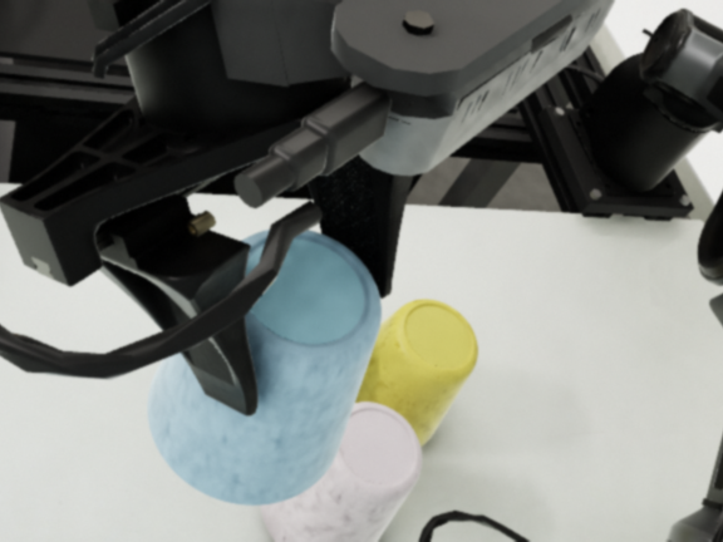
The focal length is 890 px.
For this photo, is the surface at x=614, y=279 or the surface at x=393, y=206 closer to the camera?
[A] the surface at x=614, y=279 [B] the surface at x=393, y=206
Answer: B
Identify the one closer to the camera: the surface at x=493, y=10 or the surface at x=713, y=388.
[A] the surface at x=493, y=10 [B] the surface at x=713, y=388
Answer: A
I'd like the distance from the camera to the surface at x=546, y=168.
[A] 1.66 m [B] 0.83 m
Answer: B
